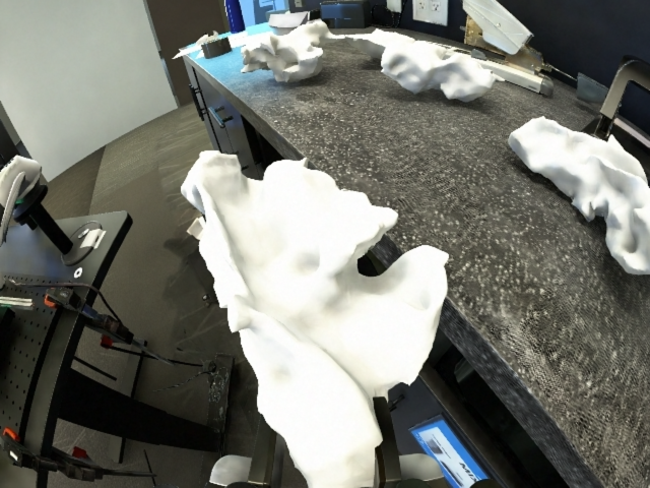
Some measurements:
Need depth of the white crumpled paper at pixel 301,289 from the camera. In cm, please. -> about 11.0 centimeters
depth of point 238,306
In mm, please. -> about 81 millimeters
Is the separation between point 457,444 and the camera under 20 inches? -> yes
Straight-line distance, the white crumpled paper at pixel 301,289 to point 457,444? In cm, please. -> about 30.3 centimeters
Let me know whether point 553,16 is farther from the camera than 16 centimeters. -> yes
